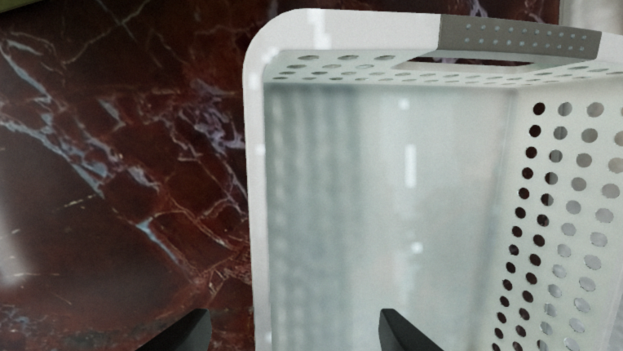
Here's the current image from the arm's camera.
Checking: how far is the surface at 263,162 from my camera right now?
=> Roughly 4 inches from the viewpoint.
Please determine whether the white basket seen at 331,193 is closer to the camera than the surface at 201,10.
=> no
I need to know: is the surface at 335,37 nearer the camera than the surface at 308,322 is?
=> yes
How far do you reckon the surface at 263,162 is from the white basket seen at 331,193?
=> That's roughly 4 inches.
Please compare the surface at 54,203 and the surface at 256,260 and say which is nearer to the camera.
=> It looks like the surface at 256,260 is nearer.
Compute the depth of the surface at 395,269 in camera coordinates.
=> I'd estimate 9 inches.
